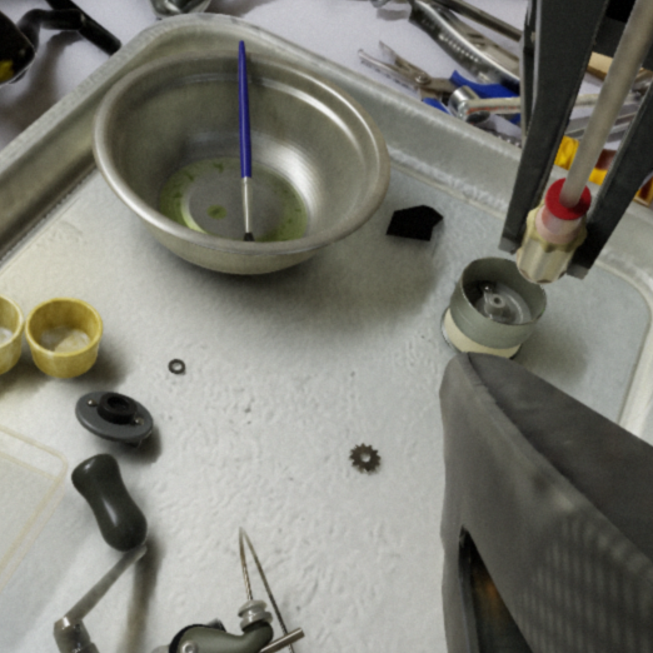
how far is it the yellow handled screwdriver at (572, 192) to the black drag knob at (119, 420)
(in centimetres) 22.2 cm.
the depth at the yellow handled screwdriver at (572, 192) in centimetres? 19.2 cm.
distance camera point (412, 183)
(in centimetres) 50.0 cm.
Distance from point (21, 588) to point (164, 269) in centimetres? 15.9 cm.
How much further from the lens than point (21, 588) is point (164, 269) in centimetres? 10.2 cm.
How much farther from the camera is point (419, 175) than point (496, 628) in centimetres? 44.0 cm.
What's the camera's distance to the black drag knob at (119, 420) in centimetres? 36.1 cm.
